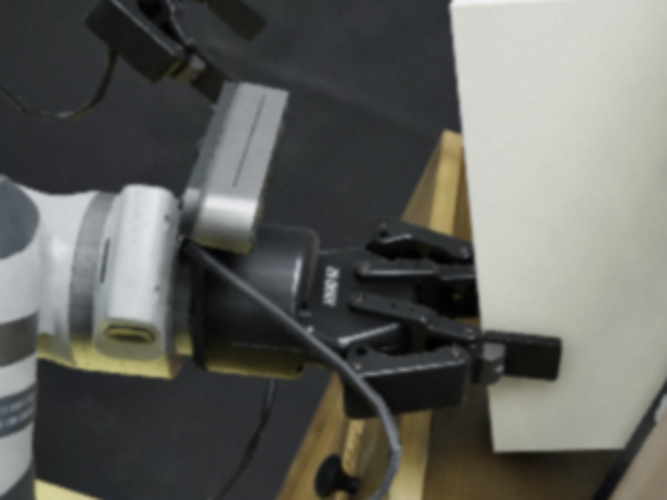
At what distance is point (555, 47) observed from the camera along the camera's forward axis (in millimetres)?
681

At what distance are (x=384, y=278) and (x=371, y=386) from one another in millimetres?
76

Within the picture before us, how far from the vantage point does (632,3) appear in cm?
66.4

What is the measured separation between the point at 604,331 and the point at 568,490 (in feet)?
0.324

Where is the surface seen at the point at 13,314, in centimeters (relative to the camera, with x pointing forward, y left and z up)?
(69.5, 13.6, -2.8)

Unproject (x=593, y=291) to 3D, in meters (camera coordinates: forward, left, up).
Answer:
(0.744, -0.123, -0.020)

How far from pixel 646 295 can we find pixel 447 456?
13.4cm

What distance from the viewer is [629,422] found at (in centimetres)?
78.2

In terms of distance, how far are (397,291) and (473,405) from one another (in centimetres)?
8.8

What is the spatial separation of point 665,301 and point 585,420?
8.1cm

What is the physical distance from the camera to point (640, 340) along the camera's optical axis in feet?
2.475

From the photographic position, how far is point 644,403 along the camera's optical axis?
0.774 metres

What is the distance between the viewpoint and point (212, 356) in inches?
30.49

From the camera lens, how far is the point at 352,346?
75.5 centimetres

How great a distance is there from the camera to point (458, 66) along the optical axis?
0.693 m

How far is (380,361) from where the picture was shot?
2.416 feet

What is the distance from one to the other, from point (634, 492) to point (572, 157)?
27.3cm

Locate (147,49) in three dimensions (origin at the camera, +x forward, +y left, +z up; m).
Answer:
(0.977, 0.112, 0.121)
